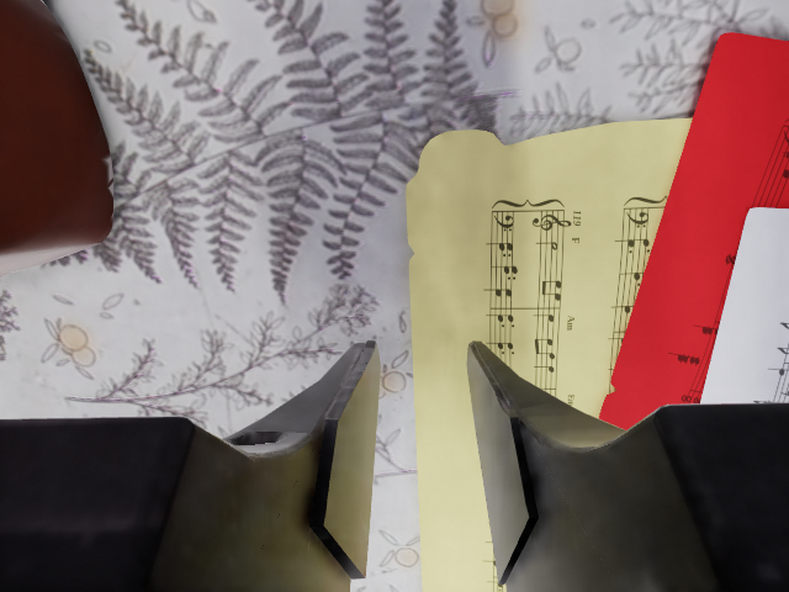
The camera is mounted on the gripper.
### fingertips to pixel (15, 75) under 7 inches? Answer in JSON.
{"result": true}

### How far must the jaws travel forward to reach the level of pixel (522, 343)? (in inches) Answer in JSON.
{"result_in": 0.4}

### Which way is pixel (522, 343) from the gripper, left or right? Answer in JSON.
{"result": "right"}

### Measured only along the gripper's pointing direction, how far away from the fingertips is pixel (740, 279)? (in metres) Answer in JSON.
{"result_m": 0.019}

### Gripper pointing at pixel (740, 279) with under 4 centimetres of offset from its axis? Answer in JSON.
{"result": false}

